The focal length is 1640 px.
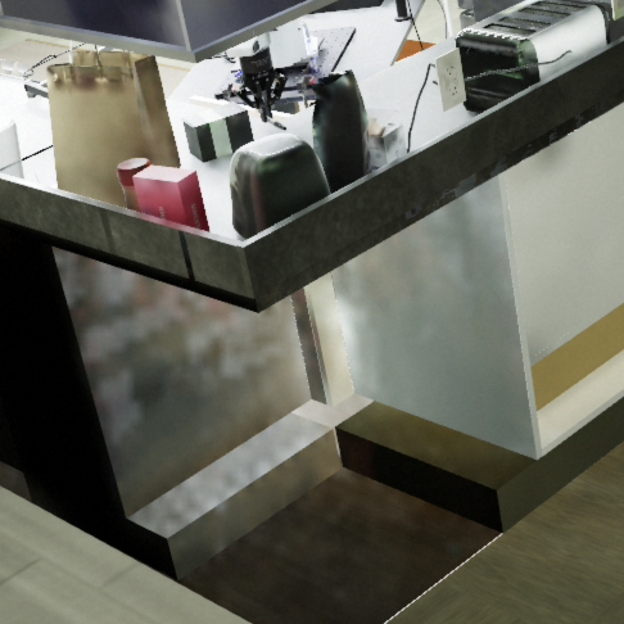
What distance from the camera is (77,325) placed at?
3.60m

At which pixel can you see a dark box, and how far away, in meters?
(212, 131), 3.664 meters

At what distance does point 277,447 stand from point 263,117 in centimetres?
80.6

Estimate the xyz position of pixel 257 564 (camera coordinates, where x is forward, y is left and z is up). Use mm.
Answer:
(3771, 126, -580)

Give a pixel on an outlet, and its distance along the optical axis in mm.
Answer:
[448, 87], 3256 mm

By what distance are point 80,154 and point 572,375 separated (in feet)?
4.25

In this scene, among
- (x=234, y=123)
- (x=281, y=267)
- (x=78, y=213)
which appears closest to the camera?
(x=281, y=267)

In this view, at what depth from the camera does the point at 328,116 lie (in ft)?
10.59

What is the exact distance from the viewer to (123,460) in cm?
377.9

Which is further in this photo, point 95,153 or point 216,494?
point 216,494

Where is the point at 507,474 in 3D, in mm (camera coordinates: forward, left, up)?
(3703, -442, -367)

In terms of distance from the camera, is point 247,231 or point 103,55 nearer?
point 247,231

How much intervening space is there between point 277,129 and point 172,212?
0.68 metres

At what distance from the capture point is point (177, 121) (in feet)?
13.02

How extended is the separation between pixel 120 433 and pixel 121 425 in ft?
0.06

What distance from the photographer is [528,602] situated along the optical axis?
347.3 centimetres

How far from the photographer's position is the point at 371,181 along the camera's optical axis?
124.59 inches

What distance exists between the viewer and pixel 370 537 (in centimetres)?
378.7

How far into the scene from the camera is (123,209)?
3.25 meters
